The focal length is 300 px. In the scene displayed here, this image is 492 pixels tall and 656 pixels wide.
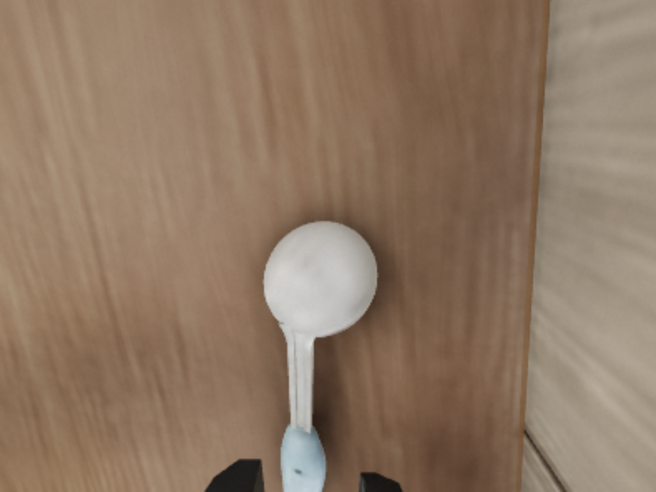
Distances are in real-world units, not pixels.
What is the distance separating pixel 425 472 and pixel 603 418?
0.076 metres

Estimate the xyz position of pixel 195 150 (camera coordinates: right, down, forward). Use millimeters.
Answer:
(-48, -33, 109)

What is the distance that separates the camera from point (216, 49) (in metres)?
0.105

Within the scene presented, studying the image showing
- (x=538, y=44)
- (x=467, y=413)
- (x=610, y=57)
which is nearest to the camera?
(x=610, y=57)

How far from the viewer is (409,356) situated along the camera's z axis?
4.86 inches

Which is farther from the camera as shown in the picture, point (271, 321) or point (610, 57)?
point (271, 321)

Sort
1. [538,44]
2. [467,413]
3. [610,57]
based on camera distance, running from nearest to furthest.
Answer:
[610,57] < [538,44] < [467,413]

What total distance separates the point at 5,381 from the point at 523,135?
227 mm

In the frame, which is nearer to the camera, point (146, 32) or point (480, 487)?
point (146, 32)

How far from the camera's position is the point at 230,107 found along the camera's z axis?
0.353ft

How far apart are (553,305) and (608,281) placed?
0.024 metres

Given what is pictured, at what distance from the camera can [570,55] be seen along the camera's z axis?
0.099 metres

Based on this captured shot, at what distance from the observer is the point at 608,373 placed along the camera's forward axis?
0.090 metres

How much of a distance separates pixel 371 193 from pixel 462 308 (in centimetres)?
5.9

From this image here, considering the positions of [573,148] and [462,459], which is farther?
[462,459]

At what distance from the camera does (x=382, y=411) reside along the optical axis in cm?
12.7

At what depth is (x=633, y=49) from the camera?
80 millimetres

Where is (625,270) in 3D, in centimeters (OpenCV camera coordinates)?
(8.0, 0.7, 8.4)

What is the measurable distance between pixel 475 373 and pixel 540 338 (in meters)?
0.028

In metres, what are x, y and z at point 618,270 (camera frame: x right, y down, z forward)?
(0.080, 0.007, 0.086)

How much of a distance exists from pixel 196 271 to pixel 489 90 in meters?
0.124

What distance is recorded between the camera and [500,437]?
13.0 cm

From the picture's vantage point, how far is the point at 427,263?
118 mm
